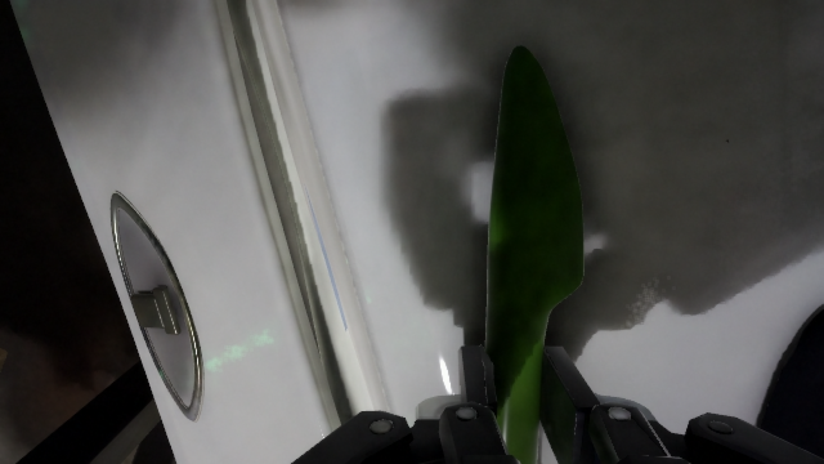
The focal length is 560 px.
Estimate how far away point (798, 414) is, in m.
0.165
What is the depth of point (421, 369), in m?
0.176
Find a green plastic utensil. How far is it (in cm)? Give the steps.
Position in the image: (541, 261)
Opposite edges: (488, 253), (584, 256)
Apparent span = √((584 − 488)² + (256 − 253)²) = 96 px
True span ≈ 2.5 cm
Depth = focal length × true span / apparent span = 560 × 2.5 / 96 = 14.6 cm
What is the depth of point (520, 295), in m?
0.149
